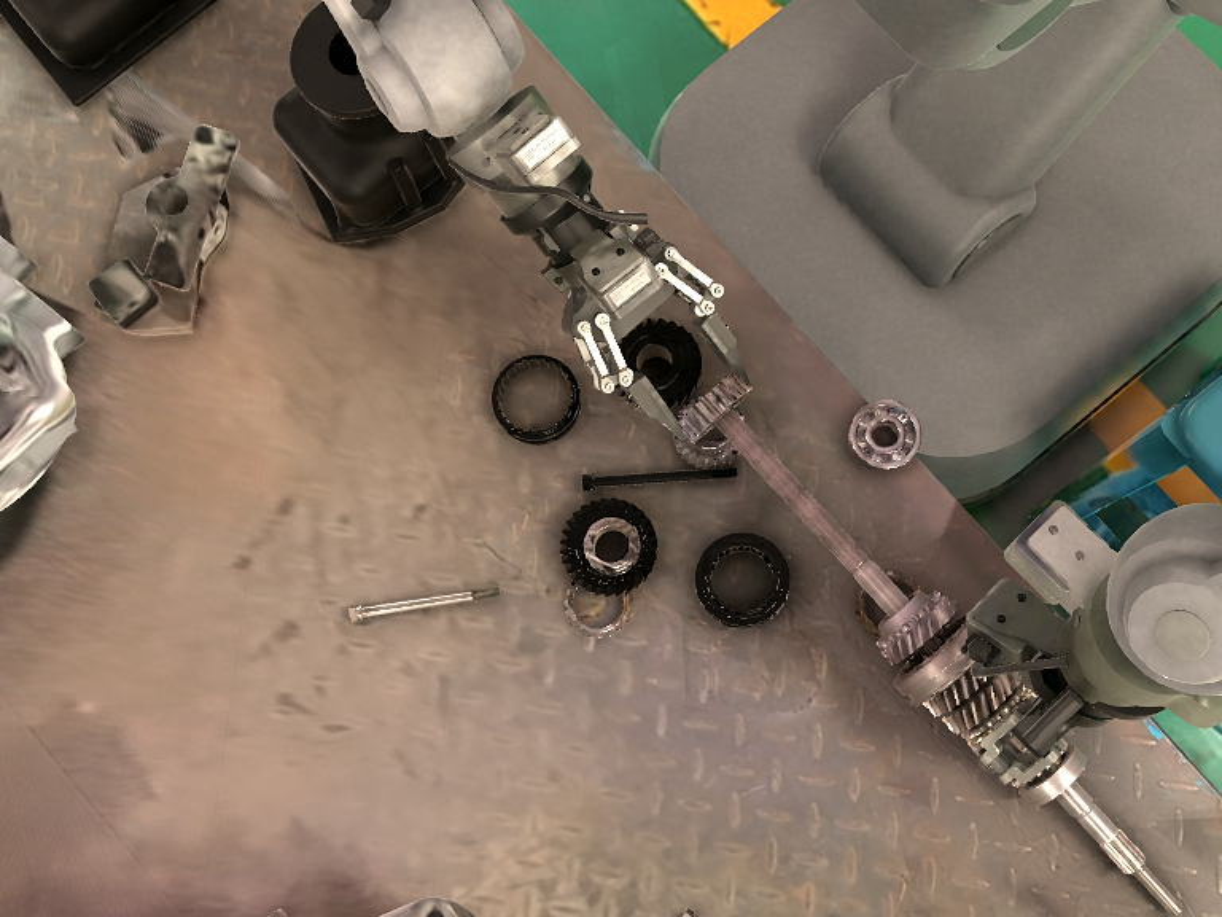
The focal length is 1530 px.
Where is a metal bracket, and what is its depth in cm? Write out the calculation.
Pixel: (177, 241)
Edge pixels: (130, 334), (204, 124)
Span in the image = √((204 − 130)² + (334 − 124)²) = 223 px
True span ≈ 17.1 cm
Depth = focal length × true span ÷ span in the image = 1530 × 17.1 ÷ 223 = 117.3 cm
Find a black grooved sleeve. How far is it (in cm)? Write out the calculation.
Pixel: (780, 562)
Edge pixels: (742, 531), (742, 628)
Span in the image = 628 − 531 = 97 px
True span ≈ 7.0 cm
Depth = focal length × true span ÷ span in the image = 1530 × 7.0 ÷ 97 = 110.4 cm
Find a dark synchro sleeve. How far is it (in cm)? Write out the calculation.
Pixel: (519, 363)
Edge pixels: (517, 359), (556, 439)
Span in the image = √((556 − 517)² + (439 − 359)²) = 89 px
True span ≈ 6.6 cm
Depth = focal length × true span ÷ span in the image = 1530 × 6.6 ÷ 89 = 113.5 cm
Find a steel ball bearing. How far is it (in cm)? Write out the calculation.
Pixel: (866, 456)
Edge pixels: (848, 436), (921, 436)
Span in the image = 921 − 848 = 73 px
True span ≈ 5.3 cm
Depth = focal length × true span ÷ span in the image = 1530 × 5.3 ÷ 73 = 111.1 cm
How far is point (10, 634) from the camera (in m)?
1.151
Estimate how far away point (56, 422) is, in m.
1.113
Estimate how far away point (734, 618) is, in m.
1.087
